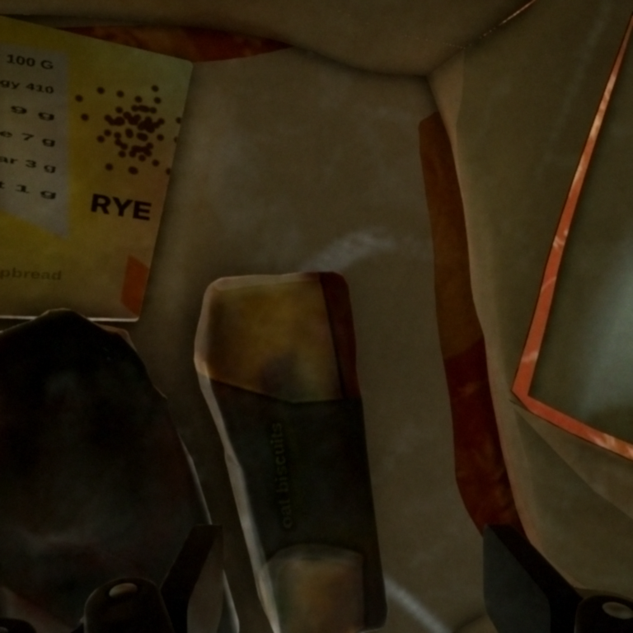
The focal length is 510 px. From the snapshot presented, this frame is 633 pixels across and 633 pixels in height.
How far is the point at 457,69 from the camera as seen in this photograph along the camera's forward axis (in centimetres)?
26.6

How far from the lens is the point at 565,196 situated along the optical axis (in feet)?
0.51

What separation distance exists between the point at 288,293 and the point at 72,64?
133 millimetres

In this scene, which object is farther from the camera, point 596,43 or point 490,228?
point 490,228

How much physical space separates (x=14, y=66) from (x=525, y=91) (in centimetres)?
20.3

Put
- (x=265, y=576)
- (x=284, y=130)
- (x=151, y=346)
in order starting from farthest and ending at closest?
(x=284, y=130) → (x=151, y=346) → (x=265, y=576)

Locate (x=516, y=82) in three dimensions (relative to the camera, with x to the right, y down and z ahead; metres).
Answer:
(0.081, -0.095, 0.209)

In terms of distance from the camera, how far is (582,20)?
175 mm

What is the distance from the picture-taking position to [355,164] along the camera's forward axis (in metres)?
0.28

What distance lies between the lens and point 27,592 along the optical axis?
0.586ft

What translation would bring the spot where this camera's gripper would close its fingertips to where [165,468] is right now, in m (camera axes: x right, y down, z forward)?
(-0.064, -0.006, 0.053)

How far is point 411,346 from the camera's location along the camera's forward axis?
0.28 meters

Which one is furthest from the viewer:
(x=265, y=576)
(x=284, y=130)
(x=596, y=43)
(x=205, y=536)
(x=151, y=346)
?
(x=284, y=130)

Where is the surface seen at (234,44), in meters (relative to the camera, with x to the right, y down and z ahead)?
(-0.041, -0.137, 0.259)

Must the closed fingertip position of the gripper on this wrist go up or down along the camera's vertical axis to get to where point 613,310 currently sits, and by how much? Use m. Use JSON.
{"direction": "up", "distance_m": 0.062}

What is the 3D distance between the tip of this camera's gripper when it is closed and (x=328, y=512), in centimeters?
6.2

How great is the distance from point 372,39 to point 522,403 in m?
0.19

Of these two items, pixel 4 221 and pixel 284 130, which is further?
pixel 284 130

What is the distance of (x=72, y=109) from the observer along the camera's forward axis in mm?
213

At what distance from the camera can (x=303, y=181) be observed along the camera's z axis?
10.53 inches

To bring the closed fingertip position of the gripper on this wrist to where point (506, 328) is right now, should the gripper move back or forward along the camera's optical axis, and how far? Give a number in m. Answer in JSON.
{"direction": "forward", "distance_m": 0.035}

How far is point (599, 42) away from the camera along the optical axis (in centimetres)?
16.3

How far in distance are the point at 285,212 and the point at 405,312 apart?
8.5 centimetres

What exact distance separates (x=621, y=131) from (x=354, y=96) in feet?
0.55

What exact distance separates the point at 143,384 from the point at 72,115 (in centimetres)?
11.7

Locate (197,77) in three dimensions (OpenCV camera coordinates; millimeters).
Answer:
(-58, -118, 252)

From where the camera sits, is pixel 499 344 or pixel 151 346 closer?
pixel 499 344
